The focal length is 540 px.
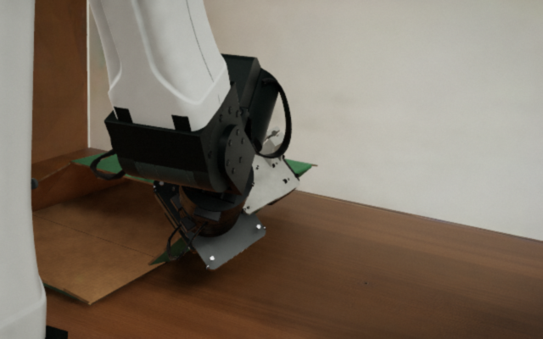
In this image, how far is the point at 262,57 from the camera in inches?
36.40

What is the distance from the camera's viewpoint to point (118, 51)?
0.967 feet

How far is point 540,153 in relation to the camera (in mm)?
795

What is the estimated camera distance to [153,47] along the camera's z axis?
0.944 ft

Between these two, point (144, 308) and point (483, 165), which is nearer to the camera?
point (144, 308)

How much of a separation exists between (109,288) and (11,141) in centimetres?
40.7

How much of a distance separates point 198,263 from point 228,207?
10.28 inches

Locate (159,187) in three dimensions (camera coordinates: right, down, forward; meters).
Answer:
(-0.106, 0.017, 0.510)

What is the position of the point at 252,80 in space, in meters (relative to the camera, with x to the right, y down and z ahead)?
(-0.015, -0.070, 0.430)

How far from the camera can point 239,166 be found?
371 mm

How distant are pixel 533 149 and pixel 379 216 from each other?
246 millimetres

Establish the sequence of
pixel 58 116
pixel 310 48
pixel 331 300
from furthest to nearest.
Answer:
pixel 58 116 > pixel 310 48 > pixel 331 300

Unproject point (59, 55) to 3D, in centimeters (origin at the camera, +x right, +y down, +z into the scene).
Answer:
(-38.7, -20.9, 98.9)

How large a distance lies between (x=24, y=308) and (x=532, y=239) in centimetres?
79.1

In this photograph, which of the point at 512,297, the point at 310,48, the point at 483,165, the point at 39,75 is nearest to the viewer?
the point at 512,297

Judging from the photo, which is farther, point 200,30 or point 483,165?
point 483,165

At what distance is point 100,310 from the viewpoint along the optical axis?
534mm

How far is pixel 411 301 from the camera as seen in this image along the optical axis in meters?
0.606

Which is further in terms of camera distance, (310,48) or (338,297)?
(310,48)

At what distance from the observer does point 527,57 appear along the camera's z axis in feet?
2.534

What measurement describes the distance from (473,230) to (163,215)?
0.473 meters

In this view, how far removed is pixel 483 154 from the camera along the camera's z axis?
825 millimetres

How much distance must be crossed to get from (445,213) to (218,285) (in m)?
0.433
